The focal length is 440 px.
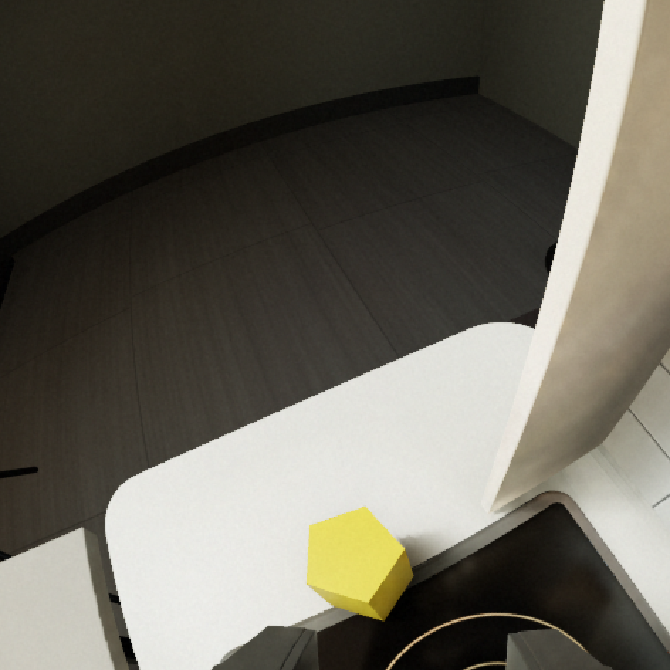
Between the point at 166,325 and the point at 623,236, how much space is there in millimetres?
1187

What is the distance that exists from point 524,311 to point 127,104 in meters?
1.658

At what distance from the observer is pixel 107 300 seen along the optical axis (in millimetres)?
1271

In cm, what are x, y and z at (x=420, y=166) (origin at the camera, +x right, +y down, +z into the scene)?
(29.0, -60.9, 149.0)

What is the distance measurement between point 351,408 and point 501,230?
1116 mm

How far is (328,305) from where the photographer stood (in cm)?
108.8

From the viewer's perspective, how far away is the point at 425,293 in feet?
3.504

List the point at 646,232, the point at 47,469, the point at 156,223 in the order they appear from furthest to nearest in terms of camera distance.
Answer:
the point at 156,223, the point at 47,469, the point at 646,232

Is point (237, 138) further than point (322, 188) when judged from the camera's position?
Yes

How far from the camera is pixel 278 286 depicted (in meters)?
1.166

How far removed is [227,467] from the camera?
0.758ft

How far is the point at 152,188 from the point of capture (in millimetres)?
1725

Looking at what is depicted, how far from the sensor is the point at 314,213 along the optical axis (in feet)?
4.492

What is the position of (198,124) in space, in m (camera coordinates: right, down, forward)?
(-0.609, -0.884, 1.681)

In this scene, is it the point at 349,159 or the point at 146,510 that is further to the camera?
the point at 349,159

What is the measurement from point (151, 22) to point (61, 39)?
35.3 centimetres

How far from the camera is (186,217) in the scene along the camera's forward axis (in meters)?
1.493
